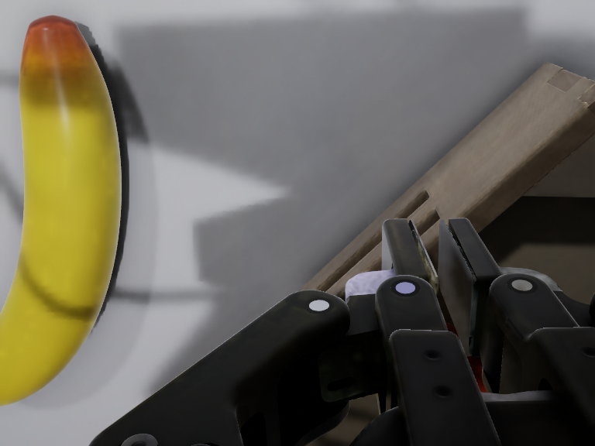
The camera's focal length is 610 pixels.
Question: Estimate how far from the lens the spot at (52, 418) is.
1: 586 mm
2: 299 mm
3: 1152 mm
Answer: 2: 299 mm

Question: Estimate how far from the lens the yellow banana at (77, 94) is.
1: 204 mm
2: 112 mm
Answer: 1: 204 mm

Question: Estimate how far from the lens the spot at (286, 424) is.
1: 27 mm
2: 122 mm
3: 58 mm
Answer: 2: 122 mm

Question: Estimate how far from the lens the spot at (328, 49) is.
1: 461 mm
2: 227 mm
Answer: 2: 227 mm

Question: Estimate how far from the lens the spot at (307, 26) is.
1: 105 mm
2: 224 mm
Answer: 2: 224 mm

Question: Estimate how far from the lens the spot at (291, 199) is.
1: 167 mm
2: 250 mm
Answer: 2: 250 mm

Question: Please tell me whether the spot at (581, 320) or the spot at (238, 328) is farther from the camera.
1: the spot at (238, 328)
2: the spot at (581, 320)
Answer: 1: the spot at (238, 328)

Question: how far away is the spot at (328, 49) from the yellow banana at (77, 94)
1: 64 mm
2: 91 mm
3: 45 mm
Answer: 2: 91 mm

